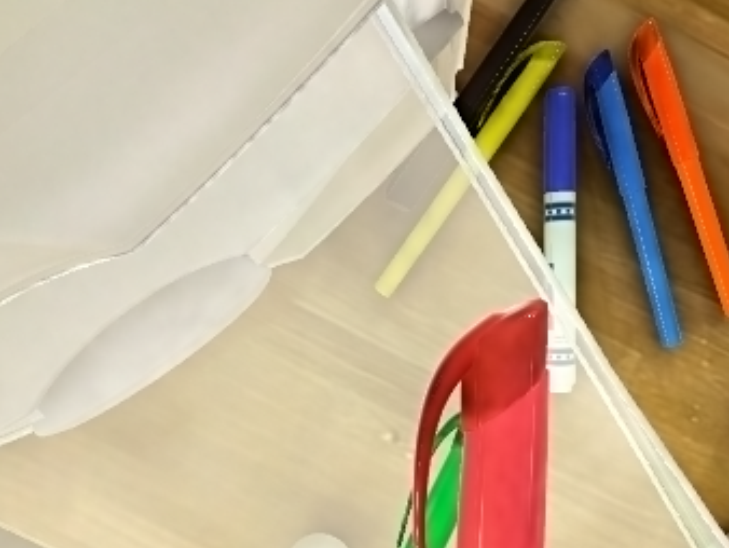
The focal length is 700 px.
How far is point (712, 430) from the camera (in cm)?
34.2
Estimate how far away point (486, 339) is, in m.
0.08
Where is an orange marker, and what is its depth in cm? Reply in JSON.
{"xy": [721, 268], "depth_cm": 32.0}
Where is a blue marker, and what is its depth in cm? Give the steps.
Pixel: (661, 292)
Edge pixels: (633, 192), (672, 347)
Apparent size = √((672 − 633)² + (347 − 192)²) = 160 px
True size ≈ 7.4 cm
Distance = focal length × true size / apparent size = 700 × 7.4 / 160 = 32.4 cm
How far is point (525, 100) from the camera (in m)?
0.31
